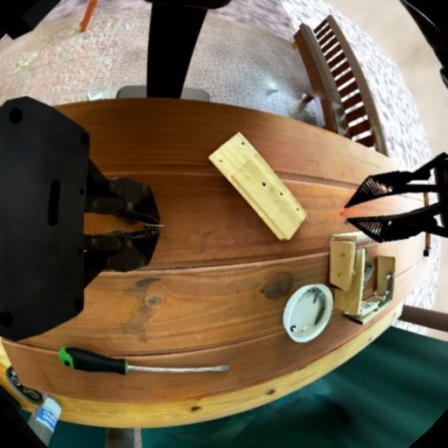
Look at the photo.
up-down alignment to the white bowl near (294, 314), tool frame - Down by 6 in.
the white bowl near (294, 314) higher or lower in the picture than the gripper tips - Lower.
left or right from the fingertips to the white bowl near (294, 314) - Right.
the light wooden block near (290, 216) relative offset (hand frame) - Right by 6 in; up by 1 in; forward by 3 in.
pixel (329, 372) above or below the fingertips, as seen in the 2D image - Below.
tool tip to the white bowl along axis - 4 in.
